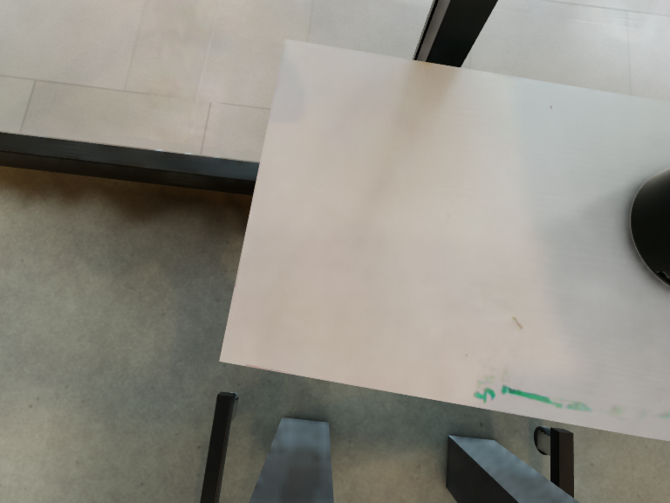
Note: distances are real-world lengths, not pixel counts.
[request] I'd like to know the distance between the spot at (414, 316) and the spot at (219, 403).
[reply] ~29.3 inches
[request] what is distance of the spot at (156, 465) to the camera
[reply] Estimated at 40.1 inches.
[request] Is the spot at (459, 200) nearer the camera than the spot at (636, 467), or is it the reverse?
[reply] The spot at (459, 200) is the nearer one.
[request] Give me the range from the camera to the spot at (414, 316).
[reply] The depth is 15.3 inches.
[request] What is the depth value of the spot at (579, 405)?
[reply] Roughly 14.9 inches.
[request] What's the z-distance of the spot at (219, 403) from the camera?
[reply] Roughly 36.7 inches.
